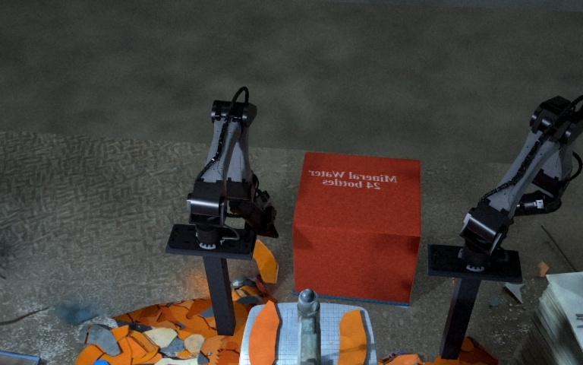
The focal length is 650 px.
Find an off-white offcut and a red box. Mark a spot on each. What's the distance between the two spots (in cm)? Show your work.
Off-white offcut: at (156, 335), depth ≈ 184.2 cm
Red box: at (368, 244), depth ≈ 174.0 cm
Gap across the image ≈ 64.8 cm
Depth gap = 184.2 - 174.0 = 10.2 cm
Distance = sqrt(gap across the image^2 + depth gap^2) = sqrt(64.8^2 + 10.2^2) = 65.6 cm
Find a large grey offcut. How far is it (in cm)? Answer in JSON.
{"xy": [94, 338], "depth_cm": 184.5}
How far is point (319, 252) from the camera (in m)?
1.793
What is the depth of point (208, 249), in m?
1.539
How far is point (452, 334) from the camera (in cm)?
168.1
